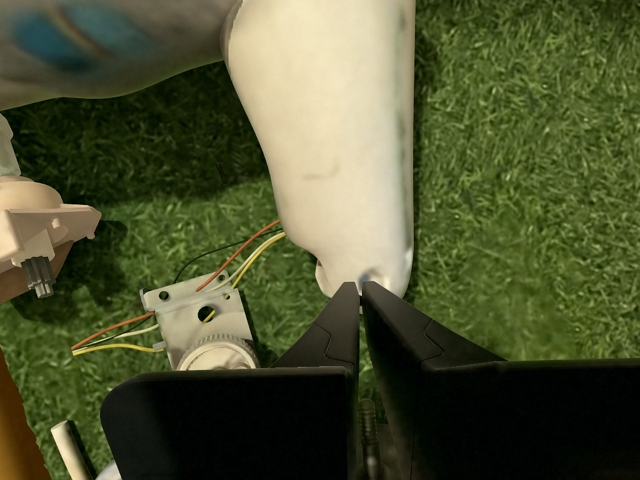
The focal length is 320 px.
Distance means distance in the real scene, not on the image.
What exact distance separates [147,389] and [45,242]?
150 mm

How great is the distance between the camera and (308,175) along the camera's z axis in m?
0.12

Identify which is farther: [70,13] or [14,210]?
[14,210]

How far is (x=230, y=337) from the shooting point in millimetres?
147

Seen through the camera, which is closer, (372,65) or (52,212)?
(372,65)

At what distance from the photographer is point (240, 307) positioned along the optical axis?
16.6 centimetres

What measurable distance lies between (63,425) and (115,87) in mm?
168

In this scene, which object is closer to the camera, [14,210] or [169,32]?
[169,32]

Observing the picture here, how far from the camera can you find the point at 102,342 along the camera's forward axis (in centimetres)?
16.6

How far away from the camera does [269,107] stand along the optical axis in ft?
0.37

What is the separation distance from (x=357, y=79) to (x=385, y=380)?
0.306 ft

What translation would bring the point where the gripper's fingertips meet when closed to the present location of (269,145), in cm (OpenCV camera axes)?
(-3.1, -5.5, 0.9)

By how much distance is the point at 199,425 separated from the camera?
38 mm

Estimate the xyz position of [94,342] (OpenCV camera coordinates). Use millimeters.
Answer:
(-118, 54, 166)

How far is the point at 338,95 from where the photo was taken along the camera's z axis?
108 millimetres

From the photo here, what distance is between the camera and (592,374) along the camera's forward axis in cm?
3.4

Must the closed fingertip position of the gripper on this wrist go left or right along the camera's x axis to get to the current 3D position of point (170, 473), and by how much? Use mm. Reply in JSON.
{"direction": "left", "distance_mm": 31}

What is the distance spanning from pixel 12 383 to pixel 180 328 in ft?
0.68

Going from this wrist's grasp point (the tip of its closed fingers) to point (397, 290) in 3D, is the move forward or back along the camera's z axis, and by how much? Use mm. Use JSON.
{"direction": "forward", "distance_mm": 24}

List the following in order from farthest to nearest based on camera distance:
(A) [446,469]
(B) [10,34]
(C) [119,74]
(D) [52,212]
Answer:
(D) [52,212], (C) [119,74], (B) [10,34], (A) [446,469]

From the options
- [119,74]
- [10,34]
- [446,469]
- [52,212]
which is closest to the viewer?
[446,469]

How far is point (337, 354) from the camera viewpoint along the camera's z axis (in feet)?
0.20

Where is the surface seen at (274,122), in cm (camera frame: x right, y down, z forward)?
(-1.6, -4.2, 11.4)

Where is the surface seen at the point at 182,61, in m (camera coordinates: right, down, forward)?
(-0.052, -0.067, 0.120)

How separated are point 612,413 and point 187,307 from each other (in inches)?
6.21

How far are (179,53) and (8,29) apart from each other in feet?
0.15

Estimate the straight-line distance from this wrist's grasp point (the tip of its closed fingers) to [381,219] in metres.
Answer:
0.03
